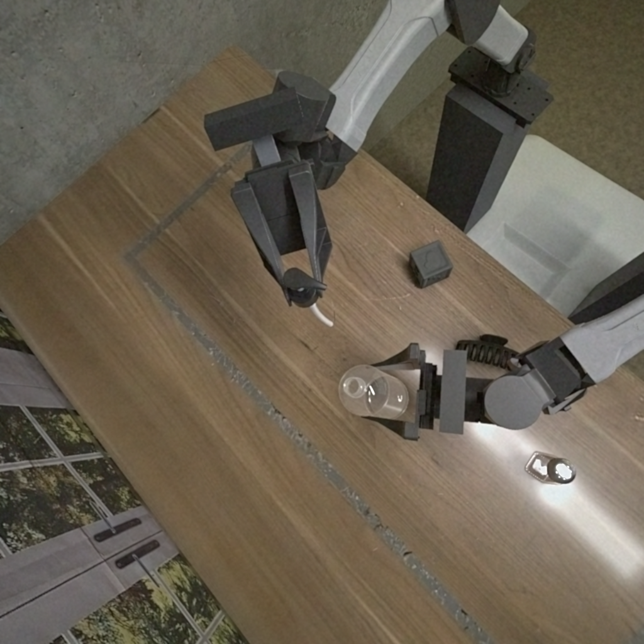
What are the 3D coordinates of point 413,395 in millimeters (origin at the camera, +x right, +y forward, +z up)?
(153, 770, -124)

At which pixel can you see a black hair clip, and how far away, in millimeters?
[498, 342], 746 millimeters

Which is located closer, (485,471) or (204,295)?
(485,471)

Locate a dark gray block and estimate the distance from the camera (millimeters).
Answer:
(427, 261), 768 millimeters

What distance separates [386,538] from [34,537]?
48.3cm

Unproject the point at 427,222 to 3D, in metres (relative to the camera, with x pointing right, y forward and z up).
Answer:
(0.193, 0.842, 0.182)

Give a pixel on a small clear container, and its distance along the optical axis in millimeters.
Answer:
(532, 466), 690 millimeters

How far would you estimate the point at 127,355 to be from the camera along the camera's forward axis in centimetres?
85.1

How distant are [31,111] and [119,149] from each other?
180 millimetres

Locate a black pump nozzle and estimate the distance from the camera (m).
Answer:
(299, 284), 0.415 m

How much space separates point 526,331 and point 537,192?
763 mm

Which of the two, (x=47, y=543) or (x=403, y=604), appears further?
(x=403, y=604)

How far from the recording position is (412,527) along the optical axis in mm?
722

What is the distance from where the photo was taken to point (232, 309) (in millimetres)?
848

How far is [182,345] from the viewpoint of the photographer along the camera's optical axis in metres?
0.842

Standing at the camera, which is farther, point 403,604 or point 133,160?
point 133,160

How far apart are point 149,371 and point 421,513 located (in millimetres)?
529

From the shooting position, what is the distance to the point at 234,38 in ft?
3.298

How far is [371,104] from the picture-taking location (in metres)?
0.553

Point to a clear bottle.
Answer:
[364, 389]

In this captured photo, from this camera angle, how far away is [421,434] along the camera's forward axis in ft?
2.473

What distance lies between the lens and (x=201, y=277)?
871 millimetres
